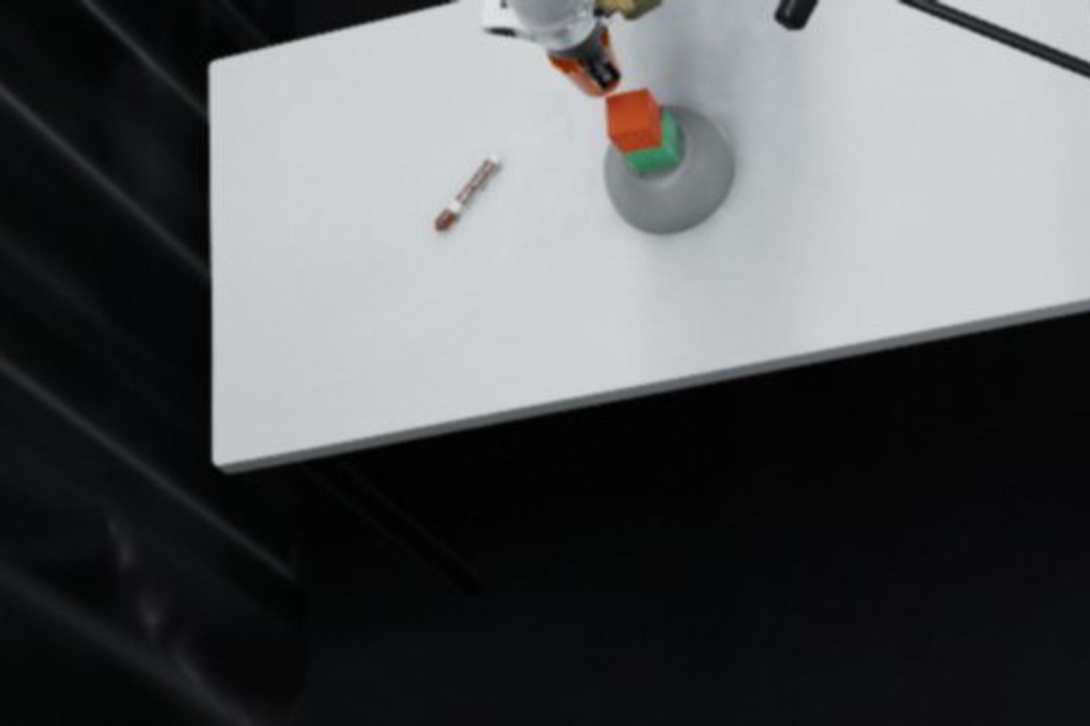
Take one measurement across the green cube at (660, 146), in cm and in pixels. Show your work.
True size ≈ 6.9 cm
Edges: (641, 171), (675, 127)
Size in pixels = √((675 − 641)² + (171 − 127)²) = 56 px
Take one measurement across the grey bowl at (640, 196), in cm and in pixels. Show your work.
True size ≈ 16.9 cm
Edges: (617, 211), (724, 131)
Size in pixels = √((724 − 617)² + (211 − 131)²) = 134 px
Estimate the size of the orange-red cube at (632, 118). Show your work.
True size ≈ 7.6 cm
Edges: (628, 90), (638, 150)
Size in pixels = √((638 − 628)² + (150 − 90)²) = 61 px
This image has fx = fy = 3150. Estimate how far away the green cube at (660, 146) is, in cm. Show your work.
Distance = focal length × true size ÷ size in pixels = 3150 × 6.9 ÷ 56 = 388.1 cm
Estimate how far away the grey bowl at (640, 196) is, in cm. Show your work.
Distance = focal length × true size ÷ size in pixels = 3150 × 16.9 ÷ 134 = 397.3 cm
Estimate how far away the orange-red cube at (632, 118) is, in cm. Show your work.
Distance = focal length × true size ÷ size in pixels = 3150 × 7.6 ÷ 61 = 392.5 cm
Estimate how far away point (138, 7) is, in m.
4.651
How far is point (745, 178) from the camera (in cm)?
396.5
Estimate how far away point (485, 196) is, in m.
4.088
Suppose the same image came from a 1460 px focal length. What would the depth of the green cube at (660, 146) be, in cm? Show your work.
Distance = focal length × true size ÷ size in pixels = 1460 × 6.9 ÷ 56 = 179.9 cm
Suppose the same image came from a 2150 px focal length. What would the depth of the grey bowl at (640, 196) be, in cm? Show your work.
Distance = focal length × true size ÷ size in pixels = 2150 × 16.9 ÷ 134 = 271.2 cm
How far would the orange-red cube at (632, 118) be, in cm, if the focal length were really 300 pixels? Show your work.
Distance = focal length × true size ÷ size in pixels = 300 × 7.6 ÷ 61 = 37.4 cm
